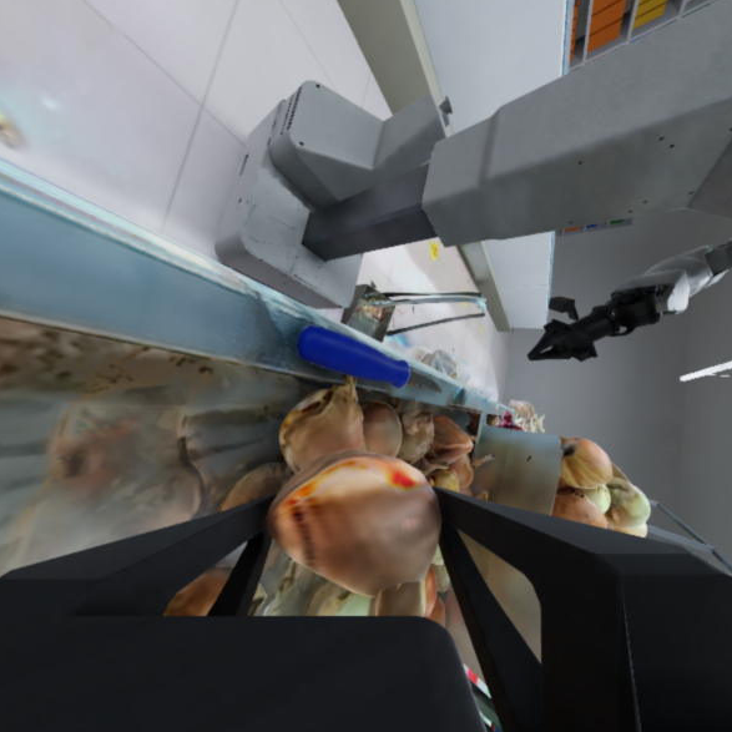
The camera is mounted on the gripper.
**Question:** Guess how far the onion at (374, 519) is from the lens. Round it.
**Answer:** around 8 centimeters

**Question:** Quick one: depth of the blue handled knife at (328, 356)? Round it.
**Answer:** around 15 centimeters

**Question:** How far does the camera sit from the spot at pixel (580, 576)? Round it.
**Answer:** around 4 centimeters

